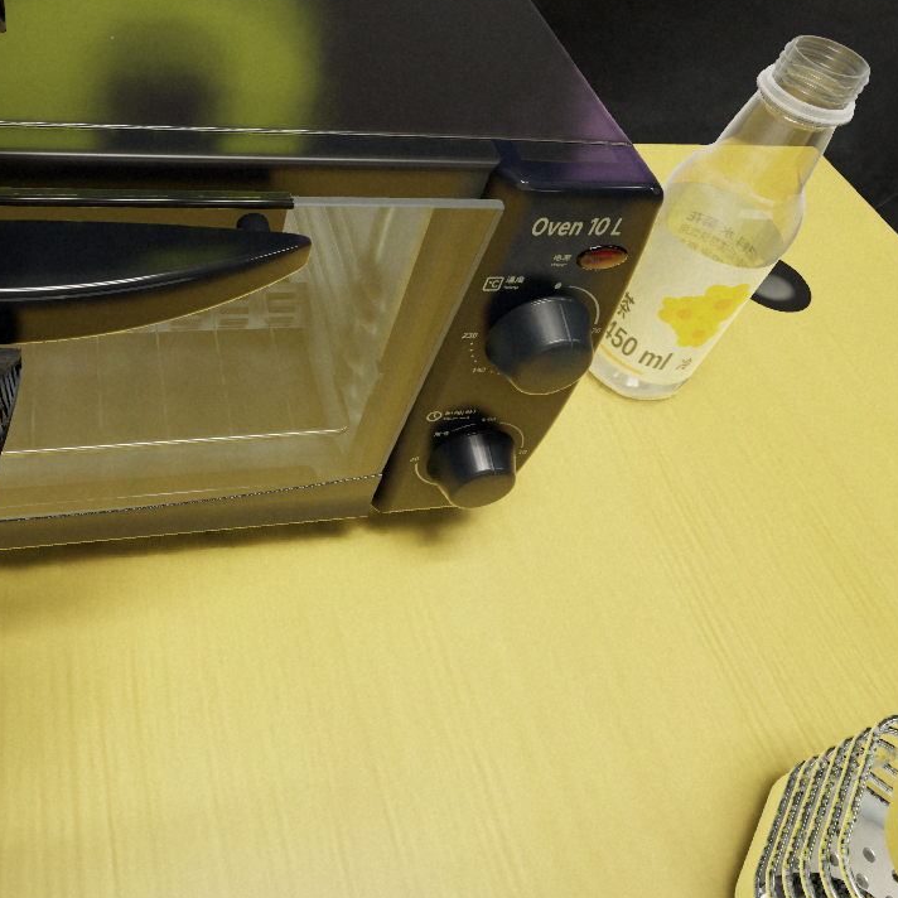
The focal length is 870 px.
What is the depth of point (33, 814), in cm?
29.7
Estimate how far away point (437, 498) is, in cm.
37.2
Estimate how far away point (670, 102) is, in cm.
82.5
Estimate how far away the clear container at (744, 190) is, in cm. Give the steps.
True size ≈ 19.2 cm
Endpoints: (600, 379), (852, 50)
Size in pixels = √((852 - 600)² + (379 - 50)²) = 414 px
Depth = focal length · true size / size in pixels = 870 · 19.2 / 414 = 40.3 cm
